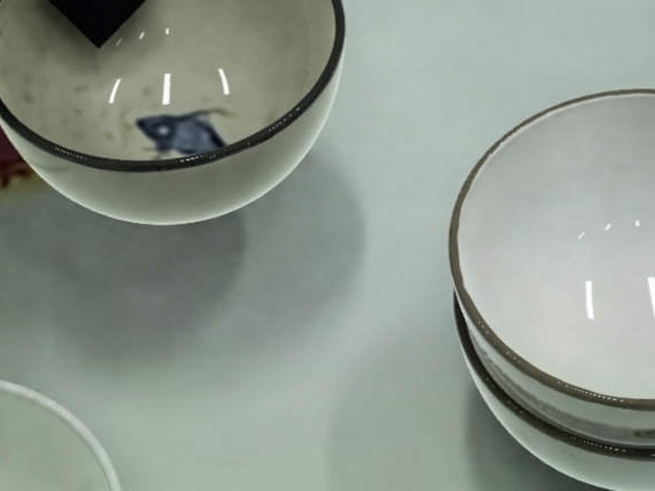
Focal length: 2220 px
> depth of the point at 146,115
29.1 inches
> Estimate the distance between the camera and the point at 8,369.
28.9 inches
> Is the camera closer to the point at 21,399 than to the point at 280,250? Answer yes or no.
yes
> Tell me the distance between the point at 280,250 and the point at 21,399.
5.2 inches
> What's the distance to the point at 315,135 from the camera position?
27.1 inches
